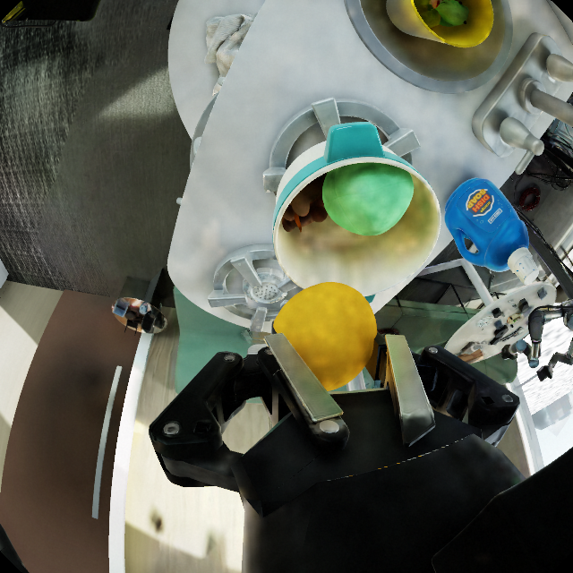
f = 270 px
### Estimate the sideways and vertical offset of the blue bottle at (x=467, y=219) from the gripper's line of sight. (Unit: m)
right by 0.156; up by 0.080

### In gripper-forward terms, how far away is the blue bottle at (x=467, y=219) from the tips (m)? Leave out the unit.
0.058

